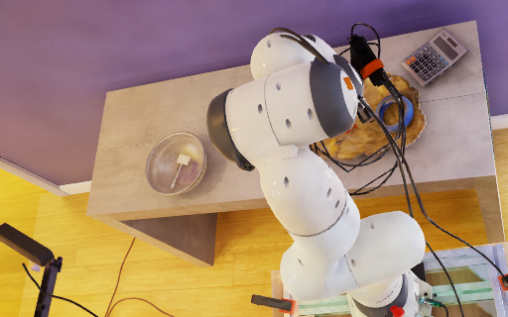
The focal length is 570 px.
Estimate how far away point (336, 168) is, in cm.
152.3
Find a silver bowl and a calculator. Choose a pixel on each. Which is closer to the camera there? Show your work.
Silver bowl: at (166, 158), depth ≈ 173.3 cm
Calculator: at (436, 63), depth ≈ 150.8 cm
Compare the depths: 150.8 < 173.3
Closer: calculator
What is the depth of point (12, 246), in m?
1.26
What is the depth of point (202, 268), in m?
2.43
